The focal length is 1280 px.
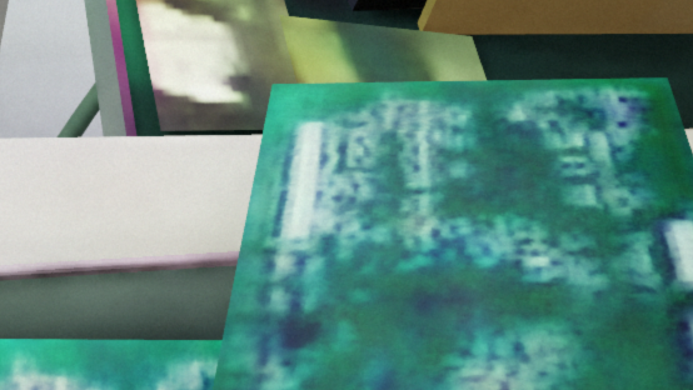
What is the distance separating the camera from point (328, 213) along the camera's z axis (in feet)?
0.896

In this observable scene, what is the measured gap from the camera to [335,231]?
0.267 m

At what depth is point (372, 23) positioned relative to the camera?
0.432 metres

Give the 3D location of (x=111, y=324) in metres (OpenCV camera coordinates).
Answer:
(-0.058, 0.032, 0.326)

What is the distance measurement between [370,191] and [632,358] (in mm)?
75

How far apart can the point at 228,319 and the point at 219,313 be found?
92 millimetres

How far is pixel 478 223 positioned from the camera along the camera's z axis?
26.7 centimetres

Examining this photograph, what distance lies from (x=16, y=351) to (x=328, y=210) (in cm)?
8.2

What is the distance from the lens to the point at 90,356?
304 millimetres

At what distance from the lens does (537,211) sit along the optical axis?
0.269 metres

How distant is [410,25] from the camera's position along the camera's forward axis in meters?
0.437

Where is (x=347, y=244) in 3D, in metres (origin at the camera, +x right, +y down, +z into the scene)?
(0.000, 0.010, 0.263)

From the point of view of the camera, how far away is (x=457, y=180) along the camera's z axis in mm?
281

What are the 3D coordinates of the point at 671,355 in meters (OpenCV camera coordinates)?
(0.059, 0.029, 0.229)

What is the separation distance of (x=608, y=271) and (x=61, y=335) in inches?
5.55

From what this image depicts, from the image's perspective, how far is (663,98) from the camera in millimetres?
306
